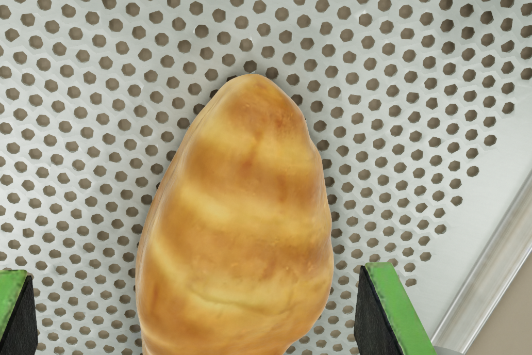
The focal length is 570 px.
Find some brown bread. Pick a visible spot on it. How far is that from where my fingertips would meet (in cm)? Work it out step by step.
Where the fingertips would meet: pixel (196, 273), depth ≈ 15.5 cm
Brown bread: pixel (258, 196), depth ≈ 17.8 cm
Forward = object depth − fingertip depth = 17.8 − 15.5 = 2.3 cm
Right of the fingertips ≈ 1.8 cm
Down from the fingertips ≈ -1.8 cm
Total distance = √(forward² + right² + down²) = √(2.3² + 1.8² + (-1.8)²) = 3.4 cm
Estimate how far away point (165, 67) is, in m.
0.201
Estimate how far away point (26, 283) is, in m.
0.134
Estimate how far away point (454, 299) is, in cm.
24.7
